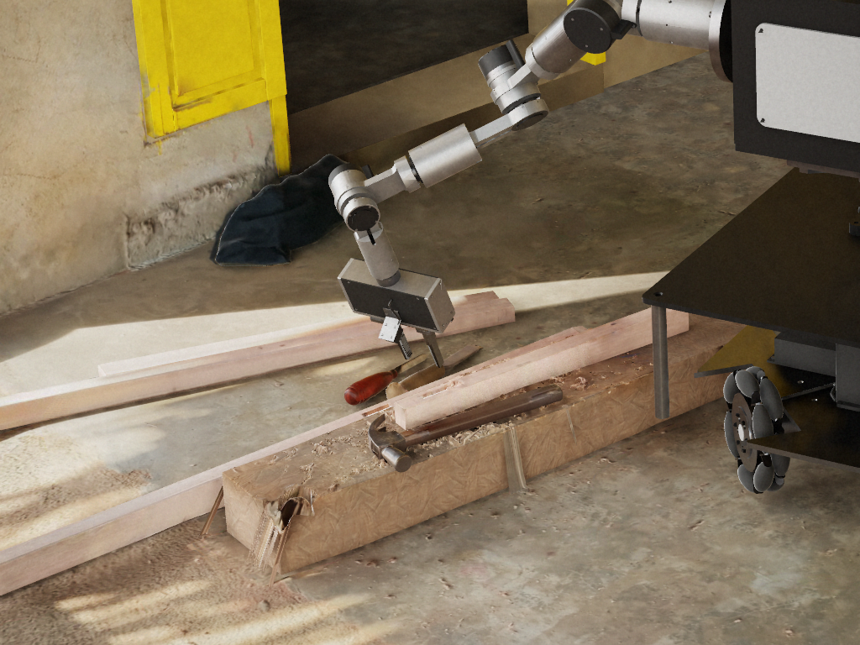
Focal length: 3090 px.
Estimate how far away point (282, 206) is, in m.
5.135
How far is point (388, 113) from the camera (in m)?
5.477
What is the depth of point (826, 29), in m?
3.884
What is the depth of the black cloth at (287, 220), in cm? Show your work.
Physical span ≈ 12.5 cm
Edge pixels: (264, 187), (305, 245)
Span in the image = √((305 - 264)² + (245 - 187)²) = 71 px
Depth = focal length × physical span / span in the image = 3090 × 12.5 / 71 = 544.0 cm
